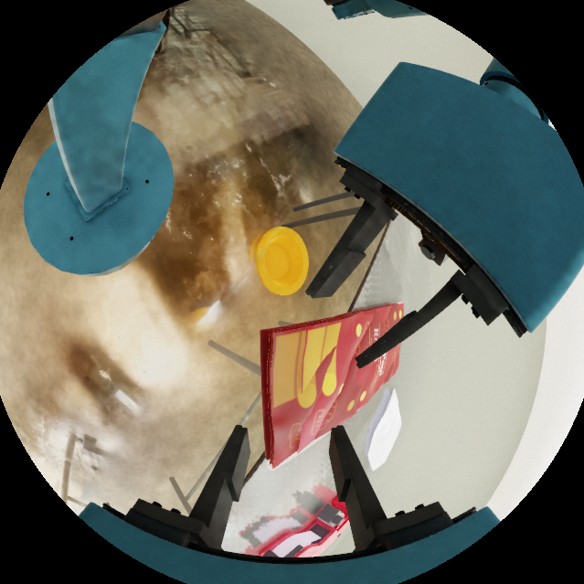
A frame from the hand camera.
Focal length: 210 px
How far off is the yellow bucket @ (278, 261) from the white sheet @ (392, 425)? 1090 mm
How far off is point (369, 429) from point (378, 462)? 222 mm
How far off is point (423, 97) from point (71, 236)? 781 mm
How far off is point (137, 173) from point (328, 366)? 777 mm
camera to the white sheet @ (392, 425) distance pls 371 mm
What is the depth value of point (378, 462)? 360 mm
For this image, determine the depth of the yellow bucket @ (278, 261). 1301 mm
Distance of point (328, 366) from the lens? 152 mm
